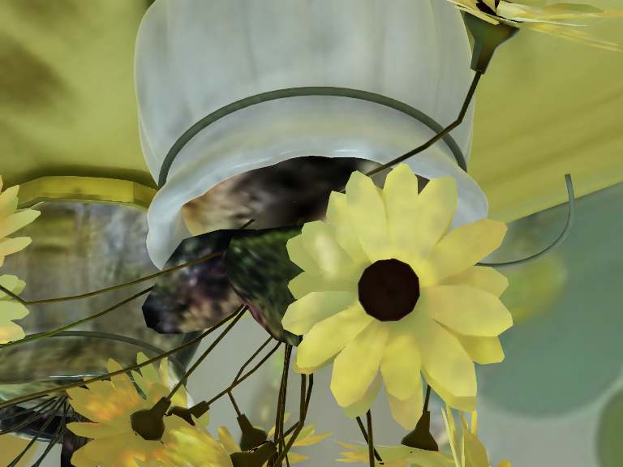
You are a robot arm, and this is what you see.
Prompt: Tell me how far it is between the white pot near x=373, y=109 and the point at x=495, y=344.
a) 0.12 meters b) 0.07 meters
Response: b

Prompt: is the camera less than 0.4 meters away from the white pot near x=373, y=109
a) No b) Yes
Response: b

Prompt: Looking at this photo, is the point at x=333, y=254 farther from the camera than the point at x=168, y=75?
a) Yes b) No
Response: b

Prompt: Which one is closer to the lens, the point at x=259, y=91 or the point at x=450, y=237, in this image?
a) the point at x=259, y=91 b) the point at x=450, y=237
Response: b

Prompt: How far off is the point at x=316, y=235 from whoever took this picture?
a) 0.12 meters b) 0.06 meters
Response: a

